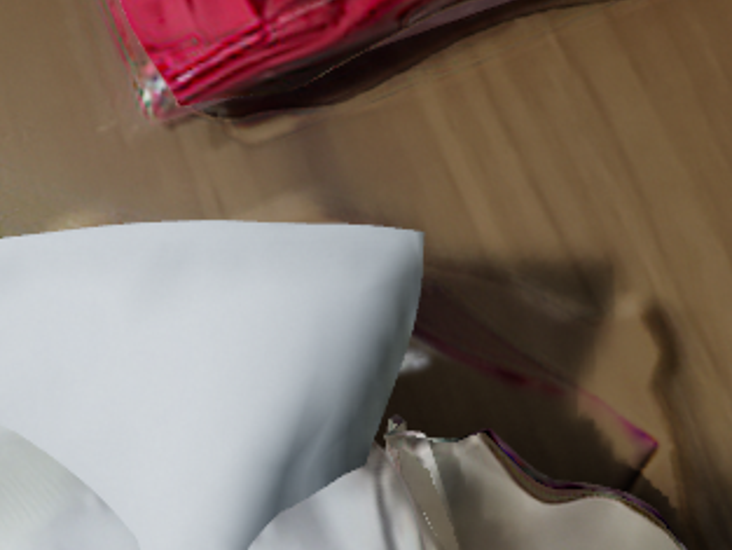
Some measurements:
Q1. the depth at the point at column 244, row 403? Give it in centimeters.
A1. 16.4 cm

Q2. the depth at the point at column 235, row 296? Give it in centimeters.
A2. 16.4 cm

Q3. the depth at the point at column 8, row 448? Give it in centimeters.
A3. 18.1 cm

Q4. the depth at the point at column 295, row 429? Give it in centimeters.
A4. 16.8 cm

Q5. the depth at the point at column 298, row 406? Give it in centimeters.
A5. 16.7 cm

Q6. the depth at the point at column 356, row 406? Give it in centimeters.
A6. 17.0 cm

